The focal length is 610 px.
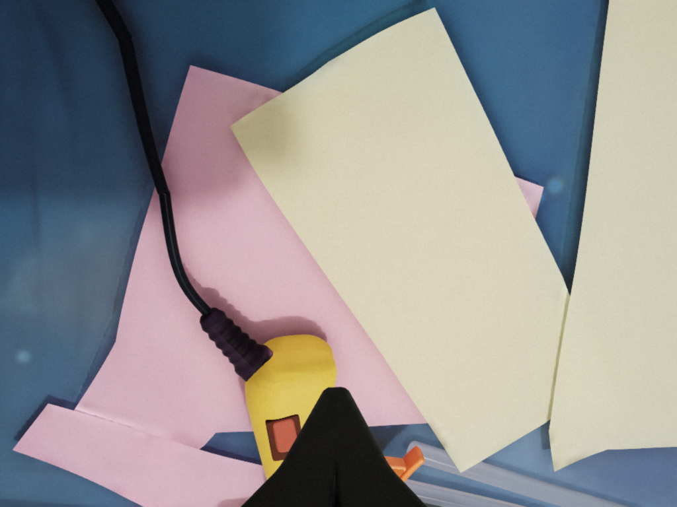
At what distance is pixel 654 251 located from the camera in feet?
0.62

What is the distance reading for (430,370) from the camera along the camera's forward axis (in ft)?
0.67

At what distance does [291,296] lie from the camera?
0.19m

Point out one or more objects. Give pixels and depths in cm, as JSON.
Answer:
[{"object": "black power cord", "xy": [132, 70], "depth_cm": 15.5}, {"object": "pale yellow paper sheet", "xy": [412, 162], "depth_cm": 17.2}]

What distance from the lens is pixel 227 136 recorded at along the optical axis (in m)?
0.17

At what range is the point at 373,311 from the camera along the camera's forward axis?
0.630ft

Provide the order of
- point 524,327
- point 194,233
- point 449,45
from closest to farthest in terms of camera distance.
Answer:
1. point 449,45
2. point 194,233
3. point 524,327

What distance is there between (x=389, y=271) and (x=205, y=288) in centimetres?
5.6

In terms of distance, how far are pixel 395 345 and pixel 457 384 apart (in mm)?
28

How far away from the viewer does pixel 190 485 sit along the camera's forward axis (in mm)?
225

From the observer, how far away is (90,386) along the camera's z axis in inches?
7.84

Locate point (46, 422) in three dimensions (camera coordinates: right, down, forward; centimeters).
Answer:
(-9.8, 5.7, 20.7)

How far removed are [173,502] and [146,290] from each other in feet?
0.31

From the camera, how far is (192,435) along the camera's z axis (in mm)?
215

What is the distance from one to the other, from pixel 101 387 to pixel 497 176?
141 mm

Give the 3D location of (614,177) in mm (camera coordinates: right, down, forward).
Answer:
(80, -22, 177)

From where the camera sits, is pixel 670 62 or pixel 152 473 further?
pixel 152 473

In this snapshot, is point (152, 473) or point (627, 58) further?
point (152, 473)
